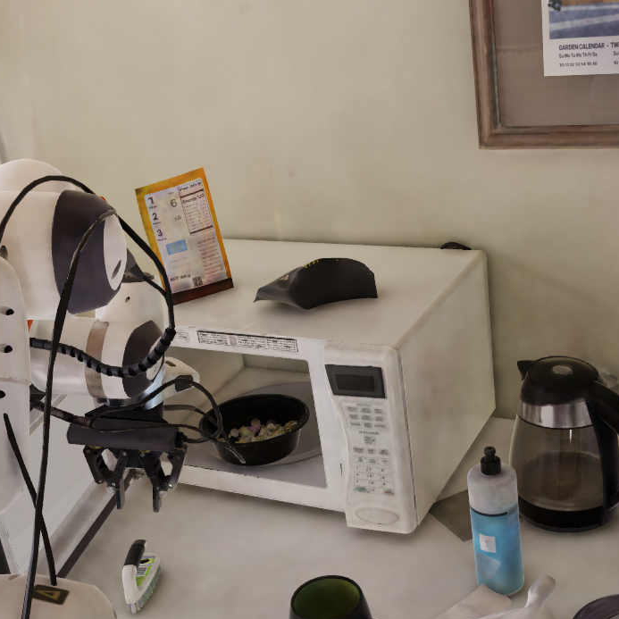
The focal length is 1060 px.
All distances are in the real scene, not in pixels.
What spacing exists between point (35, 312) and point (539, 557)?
869 millimetres

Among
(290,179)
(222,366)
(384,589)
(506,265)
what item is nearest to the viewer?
(384,589)

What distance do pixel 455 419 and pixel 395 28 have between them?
615 millimetres

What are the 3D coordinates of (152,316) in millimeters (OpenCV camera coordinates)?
(-197, 9, 1318)

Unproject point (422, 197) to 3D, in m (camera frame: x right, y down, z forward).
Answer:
(0.185, -0.184, 1.740)

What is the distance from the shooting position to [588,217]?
162.8 centimetres

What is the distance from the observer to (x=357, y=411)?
146.4 centimetres

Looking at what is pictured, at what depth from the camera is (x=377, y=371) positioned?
4.675 feet

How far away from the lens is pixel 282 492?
1.642 m

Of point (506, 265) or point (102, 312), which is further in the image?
point (506, 265)

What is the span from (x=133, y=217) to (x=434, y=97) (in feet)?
2.192

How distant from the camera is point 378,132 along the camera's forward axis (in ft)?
5.667

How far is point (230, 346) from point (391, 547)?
37.8 cm

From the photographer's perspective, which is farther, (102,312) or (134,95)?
(134,95)

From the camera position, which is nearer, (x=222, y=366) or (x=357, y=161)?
(x=357, y=161)

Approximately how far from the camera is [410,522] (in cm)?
151.8

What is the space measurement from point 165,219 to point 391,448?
1.655 feet

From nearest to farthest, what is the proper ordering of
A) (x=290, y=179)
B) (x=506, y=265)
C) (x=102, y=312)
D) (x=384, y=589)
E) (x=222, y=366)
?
(x=102, y=312), (x=384, y=589), (x=506, y=265), (x=290, y=179), (x=222, y=366)

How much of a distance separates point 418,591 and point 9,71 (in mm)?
1253

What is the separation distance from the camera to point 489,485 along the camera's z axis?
1329 millimetres

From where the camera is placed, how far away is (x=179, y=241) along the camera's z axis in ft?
5.430

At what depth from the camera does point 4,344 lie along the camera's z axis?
77.7 cm

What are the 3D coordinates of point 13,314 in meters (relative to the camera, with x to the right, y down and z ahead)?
(-0.222, 0.004, 0.791)
